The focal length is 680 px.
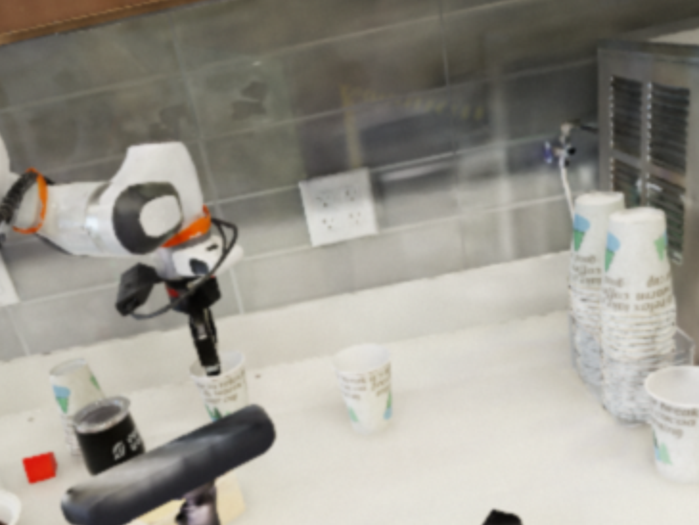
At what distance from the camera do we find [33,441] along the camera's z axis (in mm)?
1120

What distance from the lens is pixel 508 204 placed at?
1.212m

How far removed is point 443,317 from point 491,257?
13.3 centimetres

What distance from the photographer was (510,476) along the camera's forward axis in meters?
0.853

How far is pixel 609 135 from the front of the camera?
108.0 centimetres

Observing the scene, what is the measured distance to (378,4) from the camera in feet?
3.583

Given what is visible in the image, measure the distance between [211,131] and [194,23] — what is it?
157 millimetres

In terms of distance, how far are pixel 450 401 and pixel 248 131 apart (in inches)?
21.09

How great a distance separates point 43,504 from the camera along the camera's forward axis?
0.940 m

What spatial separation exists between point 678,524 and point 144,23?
38.51 inches

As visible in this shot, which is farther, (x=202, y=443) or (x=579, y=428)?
(x=579, y=428)

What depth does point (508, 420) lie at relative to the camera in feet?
3.178

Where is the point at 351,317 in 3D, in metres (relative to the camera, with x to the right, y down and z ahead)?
(0.001, 0.102, 1.236)

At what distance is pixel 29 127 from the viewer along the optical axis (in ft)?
3.575

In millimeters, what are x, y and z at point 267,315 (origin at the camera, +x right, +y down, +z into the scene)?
(-150, 97, 1219)
